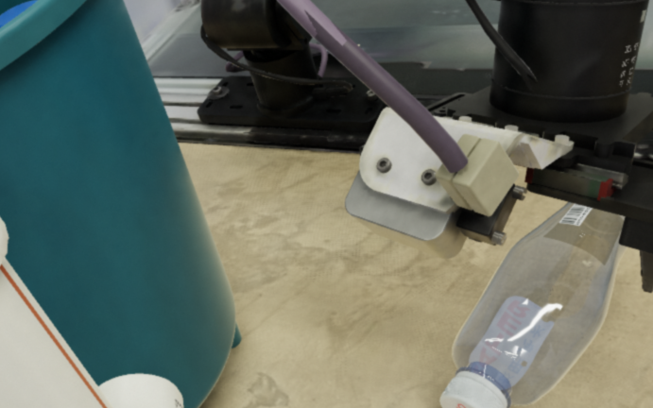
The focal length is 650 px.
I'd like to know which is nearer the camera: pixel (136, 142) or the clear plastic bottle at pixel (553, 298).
pixel (136, 142)
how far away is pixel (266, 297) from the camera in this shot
approximately 48.1 centimetres
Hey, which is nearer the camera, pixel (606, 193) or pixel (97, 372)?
pixel (606, 193)
